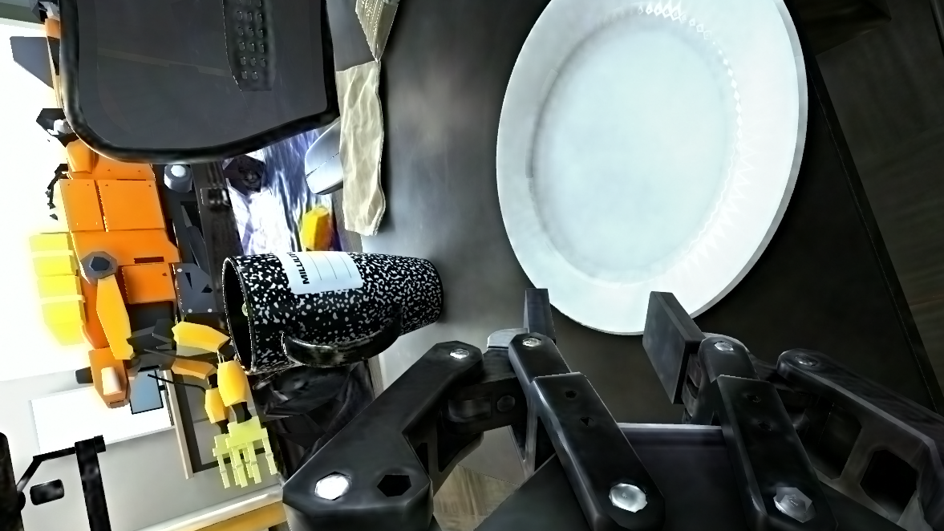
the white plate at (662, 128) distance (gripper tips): 12.1cm
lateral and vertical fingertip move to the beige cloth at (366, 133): left 17.1cm, up 2.2cm
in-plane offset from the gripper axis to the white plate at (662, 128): right 4.5cm, up 5.2cm
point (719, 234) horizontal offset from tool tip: right 6.4cm
